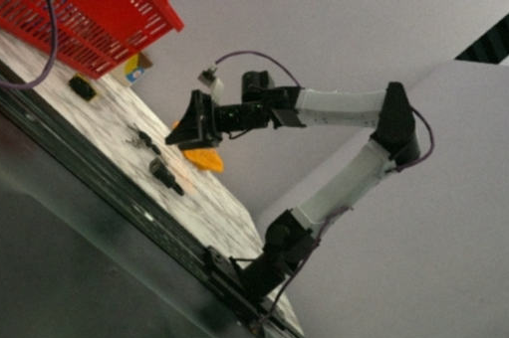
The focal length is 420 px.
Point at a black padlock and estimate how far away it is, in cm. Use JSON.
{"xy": [164, 177], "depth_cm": 81.9}
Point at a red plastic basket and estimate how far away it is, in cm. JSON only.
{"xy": [122, 19], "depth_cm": 83.1}
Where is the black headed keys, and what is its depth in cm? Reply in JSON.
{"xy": [146, 141], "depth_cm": 94.6}
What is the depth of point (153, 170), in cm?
81.2
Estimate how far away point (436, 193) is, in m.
1.077
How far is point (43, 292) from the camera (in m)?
0.329
